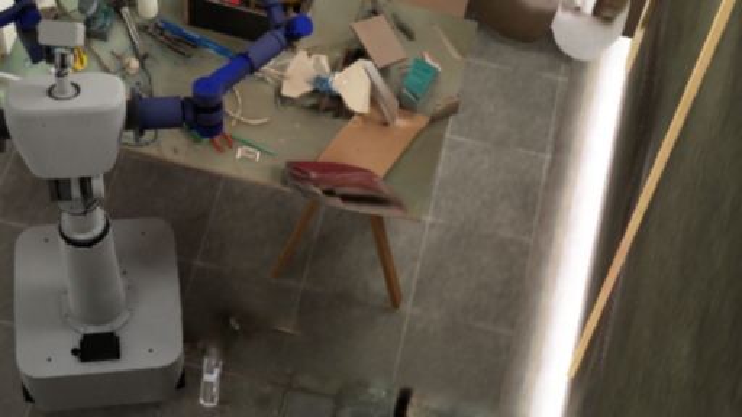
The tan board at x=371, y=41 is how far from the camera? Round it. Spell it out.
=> Four hundred seventy-one centimetres.
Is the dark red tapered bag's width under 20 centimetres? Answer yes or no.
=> Yes.
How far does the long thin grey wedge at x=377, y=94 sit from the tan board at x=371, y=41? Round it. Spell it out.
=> Eighteen centimetres.
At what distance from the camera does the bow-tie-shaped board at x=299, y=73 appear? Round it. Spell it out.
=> Four hundred sixty-nine centimetres.
